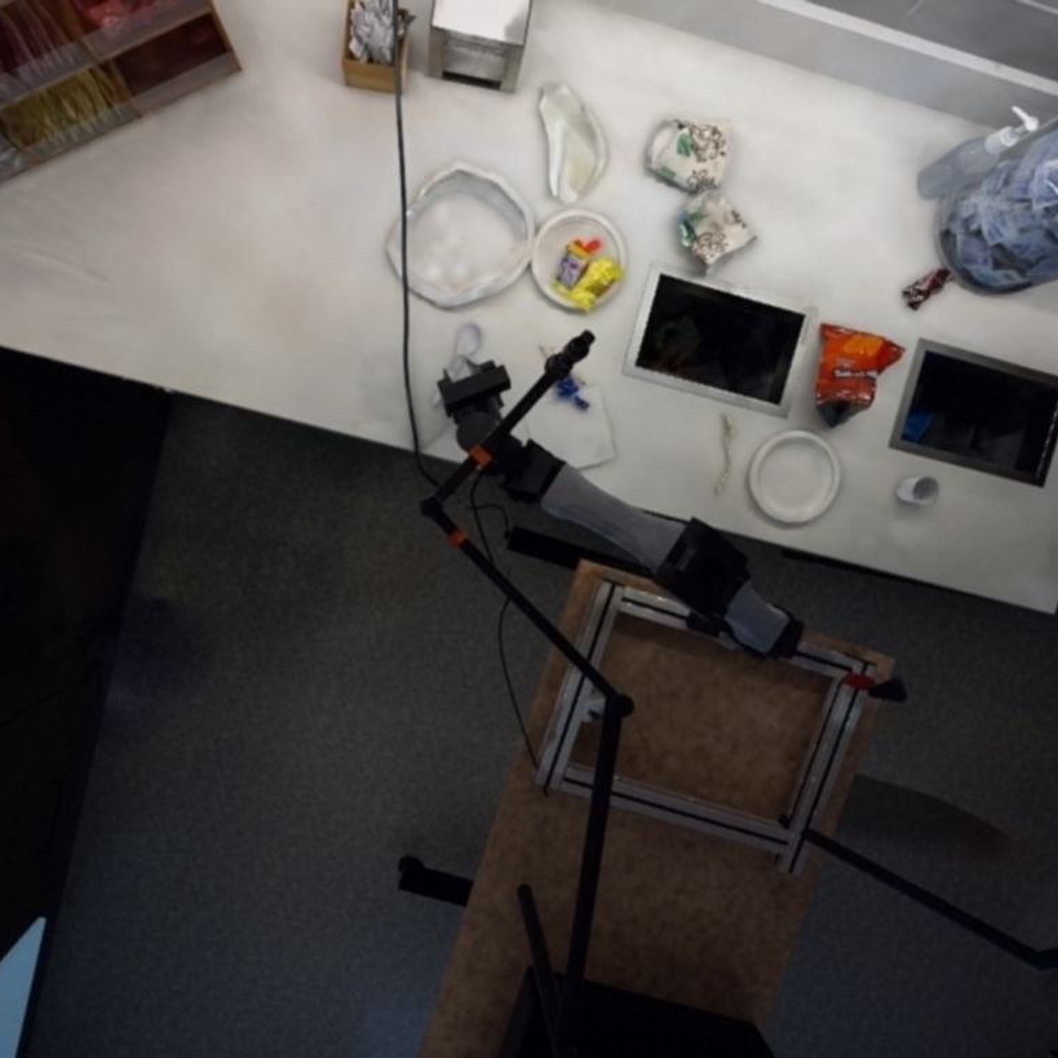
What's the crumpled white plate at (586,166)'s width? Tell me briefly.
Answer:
8.8 cm
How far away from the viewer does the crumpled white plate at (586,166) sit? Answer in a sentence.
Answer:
The camera is 103.5 cm from the crumpled white plate at (586,166).
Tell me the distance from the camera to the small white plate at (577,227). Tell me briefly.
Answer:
Somewhere near 103.8 cm.
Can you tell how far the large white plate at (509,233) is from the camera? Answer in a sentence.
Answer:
It's 103.5 cm away.
